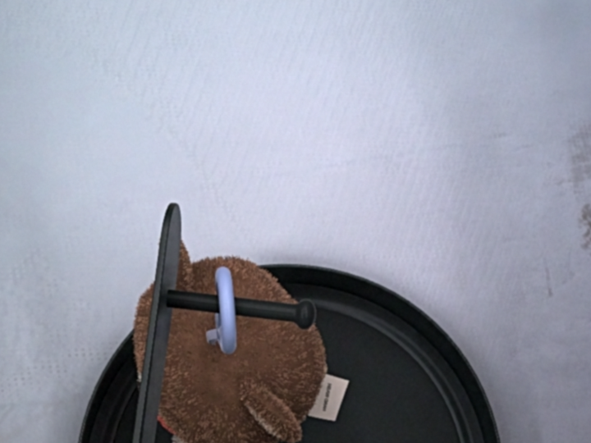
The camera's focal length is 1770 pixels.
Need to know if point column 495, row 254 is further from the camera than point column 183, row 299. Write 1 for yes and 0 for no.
1
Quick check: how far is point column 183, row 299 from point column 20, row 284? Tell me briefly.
I get 8.0 inches.
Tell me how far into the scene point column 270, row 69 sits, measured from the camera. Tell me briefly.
Estimated at 27.4 inches.
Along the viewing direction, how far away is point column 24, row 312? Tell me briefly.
26.3 inches from the camera.
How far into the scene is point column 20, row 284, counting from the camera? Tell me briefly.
I'd say 26.4 inches.
